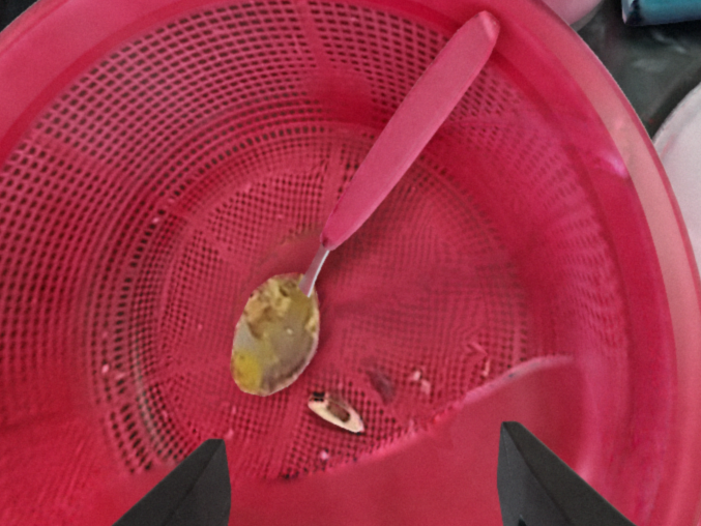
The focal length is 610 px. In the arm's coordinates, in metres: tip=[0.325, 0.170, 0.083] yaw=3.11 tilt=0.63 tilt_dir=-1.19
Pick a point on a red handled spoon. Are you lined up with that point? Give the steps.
Red handled spoon: at (273, 320)
Going straight down, the gripper lands at: (469, 380)
Gap right in the image ≈ -0.082 m
Gap up in the image ≈ 0.024 m
Image right, in the arm's axes = (cos(yaw), sin(yaw)) = (cos(3.11), sin(3.11)) = (-1.000, 0.032)
Image up, in the arm's axes = (-sin(yaw), cos(yaw)) = (-0.032, -1.000)
Move = gap right × image right + gap up × image up = -0.082 × (-1.000, 0.032) + 0.024 × (-0.032, -1.000) = (0.081, -0.027) m
Target = tip + move = (0.325, 0.170) + (0.081, -0.027) = (0.406, 0.143) m
Distance to move = √(0.081² + (-0.027)²) = 0.085 m
Lined up (within 0.02 m)? 0.085 ≥ 0.02, so no
